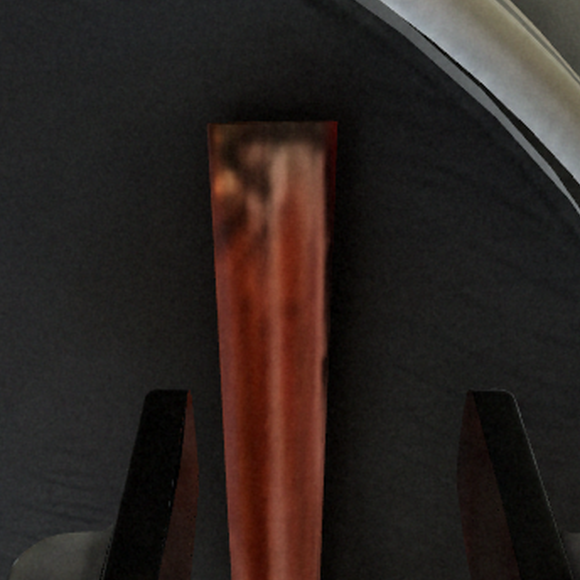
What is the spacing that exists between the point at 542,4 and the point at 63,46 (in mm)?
83

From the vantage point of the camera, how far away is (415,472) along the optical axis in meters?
0.189

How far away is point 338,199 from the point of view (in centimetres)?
15.3

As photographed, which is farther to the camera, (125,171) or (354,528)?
(354,528)

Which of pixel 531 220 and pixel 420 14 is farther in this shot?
pixel 531 220

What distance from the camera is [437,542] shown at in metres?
0.201

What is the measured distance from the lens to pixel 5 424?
0.181 m

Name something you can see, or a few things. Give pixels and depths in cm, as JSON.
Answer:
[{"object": "reddish-brown stick", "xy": [268, 186], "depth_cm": 14.8}]

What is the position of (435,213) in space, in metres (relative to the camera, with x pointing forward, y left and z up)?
(0.154, -0.025, 0.013)

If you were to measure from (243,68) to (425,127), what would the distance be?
0.102ft

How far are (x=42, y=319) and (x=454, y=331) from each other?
7.8 centimetres

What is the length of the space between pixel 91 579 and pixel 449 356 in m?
0.091

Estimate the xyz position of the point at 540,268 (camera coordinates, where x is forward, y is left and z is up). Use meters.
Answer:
(0.161, -0.045, 0.004)

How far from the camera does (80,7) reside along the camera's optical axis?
0.444ft

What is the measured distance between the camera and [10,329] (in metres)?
0.168

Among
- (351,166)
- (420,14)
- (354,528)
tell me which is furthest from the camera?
(354,528)

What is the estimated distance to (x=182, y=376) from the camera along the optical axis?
0.570ft

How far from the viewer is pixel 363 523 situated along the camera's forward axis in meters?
0.197
